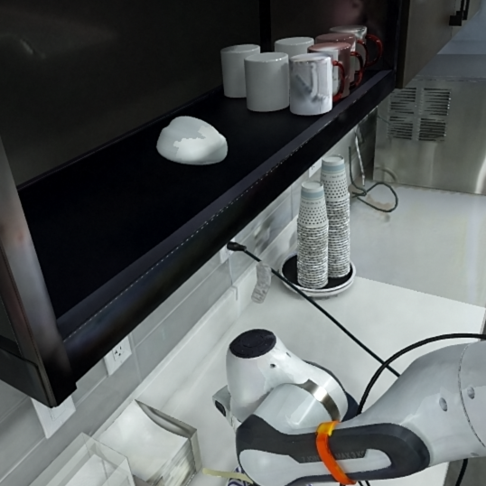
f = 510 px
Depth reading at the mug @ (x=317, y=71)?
0.867 m.
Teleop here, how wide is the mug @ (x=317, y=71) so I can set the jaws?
0.105 m.
